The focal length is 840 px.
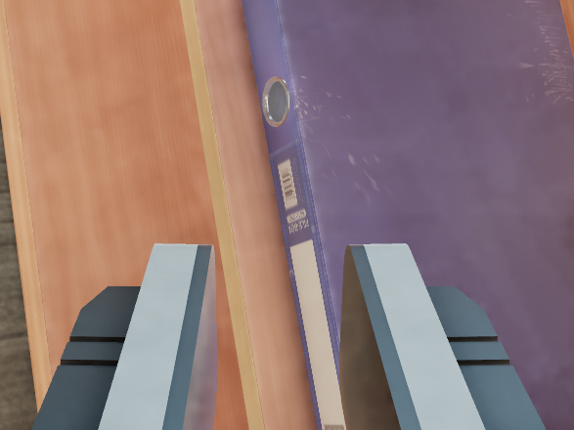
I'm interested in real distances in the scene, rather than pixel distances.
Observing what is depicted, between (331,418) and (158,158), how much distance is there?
1.676 feet

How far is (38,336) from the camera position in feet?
2.74

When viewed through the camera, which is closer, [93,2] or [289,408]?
[289,408]

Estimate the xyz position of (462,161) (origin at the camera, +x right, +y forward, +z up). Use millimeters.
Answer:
(107, 518, 33)

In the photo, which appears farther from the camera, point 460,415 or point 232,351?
point 232,351

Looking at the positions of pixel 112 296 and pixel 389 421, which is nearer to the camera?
pixel 389 421

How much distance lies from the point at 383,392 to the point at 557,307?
0.49 metres

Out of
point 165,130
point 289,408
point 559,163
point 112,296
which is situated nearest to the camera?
point 112,296

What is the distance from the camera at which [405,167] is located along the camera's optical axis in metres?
0.49

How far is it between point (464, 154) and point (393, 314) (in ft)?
1.48

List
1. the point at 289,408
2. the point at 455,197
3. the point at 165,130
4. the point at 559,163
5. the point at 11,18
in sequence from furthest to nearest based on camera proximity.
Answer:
the point at 165,130, the point at 11,18, the point at 559,163, the point at 455,197, the point at 289,408

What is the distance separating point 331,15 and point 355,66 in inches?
1.32

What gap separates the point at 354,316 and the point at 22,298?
33.09 inches

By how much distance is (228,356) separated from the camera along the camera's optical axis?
2.951 feet

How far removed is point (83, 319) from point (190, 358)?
0.72 inches

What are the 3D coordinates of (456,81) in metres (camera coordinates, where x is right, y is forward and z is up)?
(0.106, 0.530, 0.084)

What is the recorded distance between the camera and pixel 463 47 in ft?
1.77

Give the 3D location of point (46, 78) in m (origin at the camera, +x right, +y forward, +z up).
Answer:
(-0.250, 0.864, 0.142)

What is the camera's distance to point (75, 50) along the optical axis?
88.7 cm

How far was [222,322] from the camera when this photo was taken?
0.90 metres

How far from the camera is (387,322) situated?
3.16 inches

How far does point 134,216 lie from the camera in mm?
880

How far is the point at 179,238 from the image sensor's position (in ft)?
2.95
